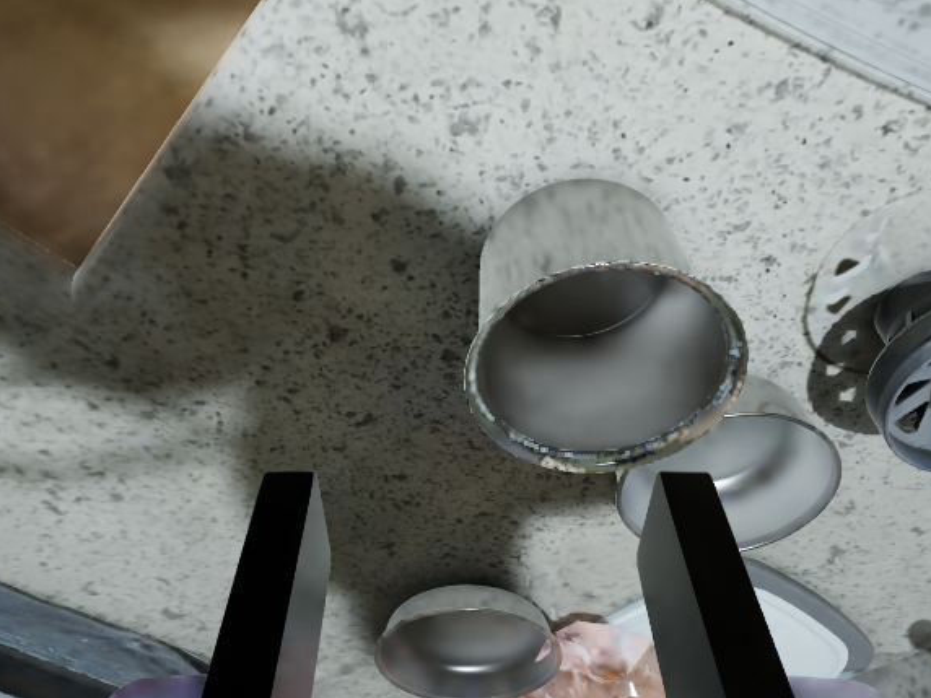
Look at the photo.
How far is the steel cup at pixel (555, 371) from me, looking through this camera? Answer in a sentence. Answer: In this image, the depth of the steel cup at pixel (555, 371) is roughly 326 mm.
How distant is the spot at pixel (344, 545) from the gripper fingertips? Answer in a sentence. Answer: The spot at pixel (344, 545) lies roughly 383 mm from the fingertips.
would 90 mm of forward travel leave the gripper short of the spot at pixel (562, 296)
Answer yes or no. Answer: Yes
